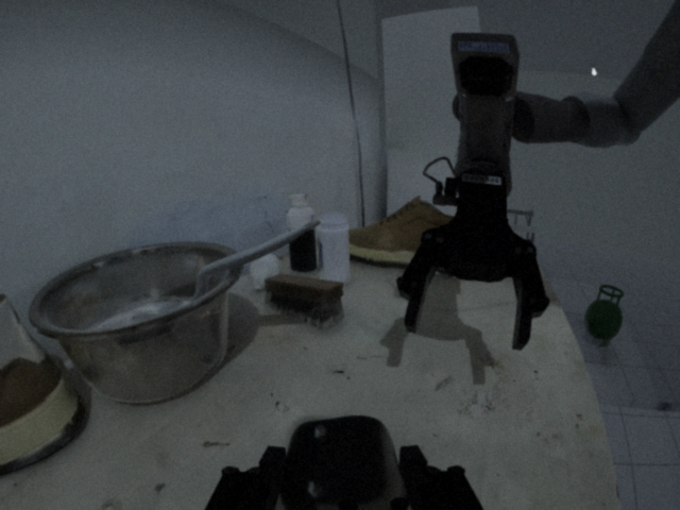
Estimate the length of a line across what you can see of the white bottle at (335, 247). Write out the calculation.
Real size ≈ 4.5 cm
Opposite edges: (318, 249), (349, 247)
Size in pixels = √((349 - 318)² + (249 - 247)²) = 31 px
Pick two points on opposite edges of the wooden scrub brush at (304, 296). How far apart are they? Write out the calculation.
Real size ≈ 5.2 cm
Opposite edges: (301, 320), (307, 277)
Size in pixels = √((307 - 301)² + (320 - 277)²) = 43 px
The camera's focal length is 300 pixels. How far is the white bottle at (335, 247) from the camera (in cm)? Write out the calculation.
Depth = focal length × real size / size in pixels = 300 × 4.5 / 31 = 43.5 cm
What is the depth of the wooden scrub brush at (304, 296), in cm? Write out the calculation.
Depth = focal length × real size / size in pixels = 300 × 5.2 / 43 = 36.3 cm
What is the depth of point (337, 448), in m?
0.114
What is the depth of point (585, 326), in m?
1.258
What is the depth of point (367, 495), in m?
0.091
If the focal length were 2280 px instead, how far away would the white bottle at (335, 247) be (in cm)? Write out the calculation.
Depth = focal length × real size / size in pixels = 2280 × 4.5 / 31 = 331.0 cm
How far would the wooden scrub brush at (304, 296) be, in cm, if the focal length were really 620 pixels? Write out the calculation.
Depth = focal length × real size / size in pixels = 620 × 5.2 / 43 = 75.0 cm
